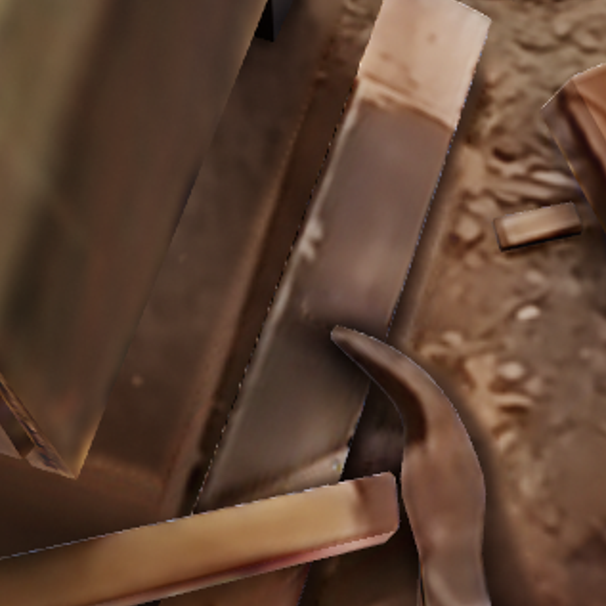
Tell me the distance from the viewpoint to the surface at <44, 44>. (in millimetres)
290 millimetres, roughly.
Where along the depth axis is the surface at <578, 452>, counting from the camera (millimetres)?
Roughly 522 millimetres from the viewpoint.
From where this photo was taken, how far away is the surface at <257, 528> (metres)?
Somewhere near 0.466 metres.
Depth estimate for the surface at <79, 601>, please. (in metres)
Roughly 0.443 metres.
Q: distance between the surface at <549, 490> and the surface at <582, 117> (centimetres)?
Close to 15.5 centimetres.
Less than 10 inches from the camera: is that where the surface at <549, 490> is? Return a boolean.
False
